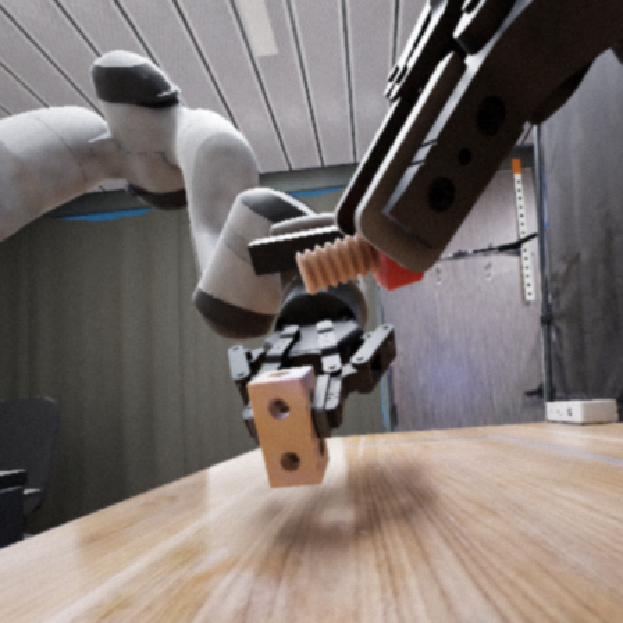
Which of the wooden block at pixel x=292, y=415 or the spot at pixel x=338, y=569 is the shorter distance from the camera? the spot at pixel x=338, y=569
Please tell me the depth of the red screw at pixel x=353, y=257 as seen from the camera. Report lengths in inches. 3.8 in
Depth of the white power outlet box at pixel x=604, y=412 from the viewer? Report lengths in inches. 22.2 in
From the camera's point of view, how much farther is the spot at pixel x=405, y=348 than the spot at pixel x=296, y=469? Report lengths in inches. 71.1 in
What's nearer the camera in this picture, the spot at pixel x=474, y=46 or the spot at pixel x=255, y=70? the spot at pixel x=474, y=46
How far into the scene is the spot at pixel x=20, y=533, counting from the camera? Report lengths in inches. 17.9 in
